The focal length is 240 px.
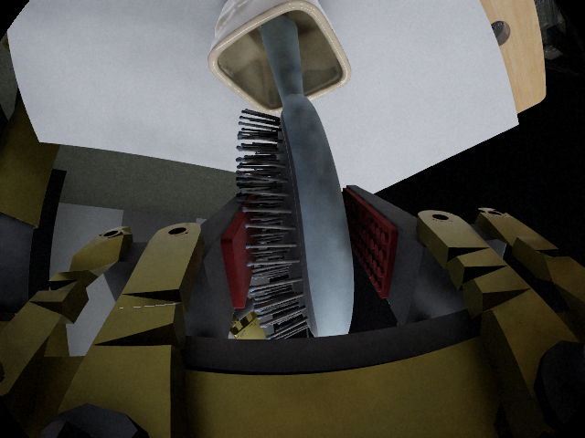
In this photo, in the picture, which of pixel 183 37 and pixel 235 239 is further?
pixel 183 37

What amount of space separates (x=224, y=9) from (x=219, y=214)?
17.9cm

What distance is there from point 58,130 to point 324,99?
17.09 inches

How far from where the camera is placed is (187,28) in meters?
0.17

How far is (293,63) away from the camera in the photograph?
12.4 centimetres

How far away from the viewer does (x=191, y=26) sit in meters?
0.16

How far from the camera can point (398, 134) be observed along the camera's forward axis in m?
0.38

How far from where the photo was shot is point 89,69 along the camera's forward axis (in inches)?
6.52

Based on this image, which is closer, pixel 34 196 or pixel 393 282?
pixel 393 282

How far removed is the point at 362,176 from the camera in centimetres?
53.6

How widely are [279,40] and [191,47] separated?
0.435ft

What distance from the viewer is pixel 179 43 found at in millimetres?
181

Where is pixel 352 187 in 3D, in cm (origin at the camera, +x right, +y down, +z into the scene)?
(2.7, -1.4, 10.2)

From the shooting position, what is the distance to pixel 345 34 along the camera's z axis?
0.639ft

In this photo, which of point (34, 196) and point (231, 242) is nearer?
point (231, 242)

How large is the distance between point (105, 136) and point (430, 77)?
500 mm

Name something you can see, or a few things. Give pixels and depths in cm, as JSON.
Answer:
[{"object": "light blue hairbrush", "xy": [324, 307], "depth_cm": 6.6}]

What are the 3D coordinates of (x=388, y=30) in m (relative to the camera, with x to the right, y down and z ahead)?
(0.106, -0.207, 0.185)
